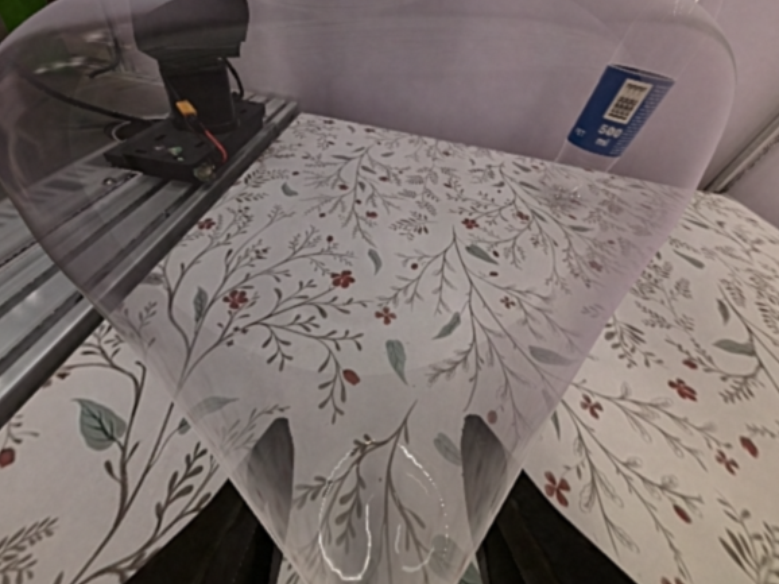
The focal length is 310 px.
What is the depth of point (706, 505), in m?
0.162
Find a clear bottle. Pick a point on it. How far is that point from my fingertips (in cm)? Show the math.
Where the fingertips would meet: pixel (377, 437), depth ≈ 9.3 cm
Clear bottle: pixel (435, 251), depth ≈ 7.9 cm
Ahead = object depth - fingertip depth = 7.9 - 9.3 = -1.4 cm
Right of the fingertips ≈ 1.5 cm
Down from the fingertips ≈ -5.3 cm
Straight-line distance = sqrt(ahead^2 + right^2 + down^2) = sqrt((-1.4)^2 + 1.5^2 + (-5.3)^2) = 5.7 cm
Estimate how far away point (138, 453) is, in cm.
14.2
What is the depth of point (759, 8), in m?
0.385
